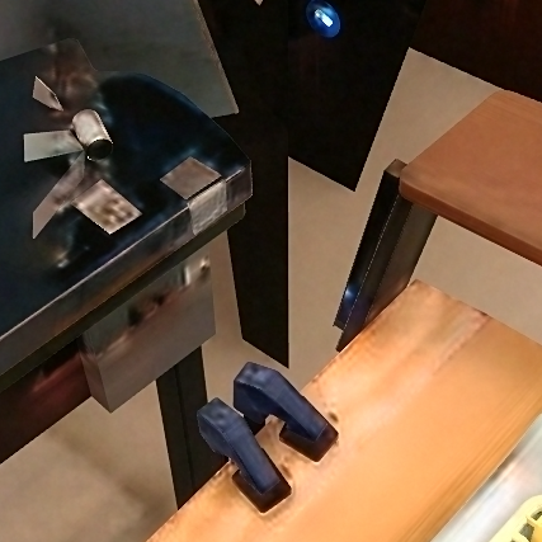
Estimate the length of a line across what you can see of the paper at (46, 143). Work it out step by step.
Real size: about 4.7 cm
Edge pixels: (24, 148), (74, 138)
Size in the image = sqrt((74 - 24)^2 + (148 - 138)^2) = 51 px
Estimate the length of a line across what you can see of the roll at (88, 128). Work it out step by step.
Real size: about 4.9 cm
Edge pixels: (80, 111), (103, 158)
Size in the image = sqrt((103 - 80)^2 + (158 - 111)^2) = 52 px
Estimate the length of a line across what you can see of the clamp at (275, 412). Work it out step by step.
Real size: about 7.7 cm
Edge pixels: (237, 374), (321, 458)
Size in the image = sqrt((321 - 237)^2 + (458 - 374)^2) = 119 px
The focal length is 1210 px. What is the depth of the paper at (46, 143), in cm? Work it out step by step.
Depth = focal length * real size / size in the image = 1210 * 4.7 / 51 = 111.5 cm
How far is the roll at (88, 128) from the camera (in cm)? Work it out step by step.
Depth = focal length * real size / size in the image = 1210 * 4.9 / 52 = 114.0 cm
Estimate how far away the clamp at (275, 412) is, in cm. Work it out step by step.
Depth = focal length * real size / size in the image = 1210 * 7.7 / 119 = 78.3 cm
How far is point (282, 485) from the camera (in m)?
0.78
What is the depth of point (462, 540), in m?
0.66
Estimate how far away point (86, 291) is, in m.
1.00
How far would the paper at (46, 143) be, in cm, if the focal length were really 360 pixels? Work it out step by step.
Depth = focal length * real size / size in the image = 360 * 4.7 / 51 = 33.2 cm
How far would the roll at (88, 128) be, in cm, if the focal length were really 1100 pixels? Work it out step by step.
Depth = focal length * real size / size in the image = 1100 * 4.9 / 52 = 103.7 cm
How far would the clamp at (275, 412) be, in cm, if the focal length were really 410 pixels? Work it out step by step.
Depth = focal length * real size / size in the image = 410 * 7.7 / 119 = 26.5 cm
